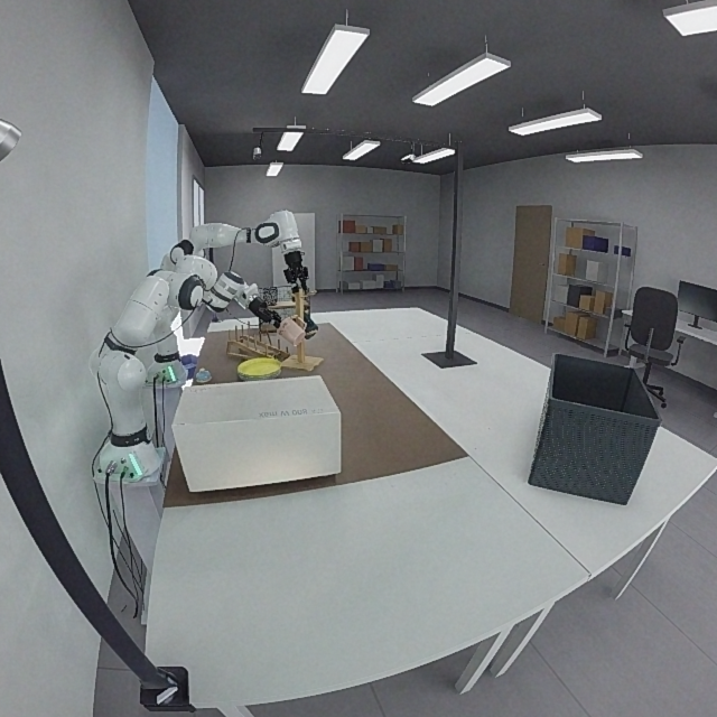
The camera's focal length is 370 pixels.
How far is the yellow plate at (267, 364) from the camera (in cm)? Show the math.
True span ≈ 18.7 cm
Edges: (237, 368), (281, 368)
Apparent span = 281 − 237 = 44 px
Distance from the camera = focal length × true span / apparent span = 370 × 18.7 / 44 = 157.2 cm
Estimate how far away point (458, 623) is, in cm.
47.3
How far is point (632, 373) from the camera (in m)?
0.91
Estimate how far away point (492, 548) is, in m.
0.63
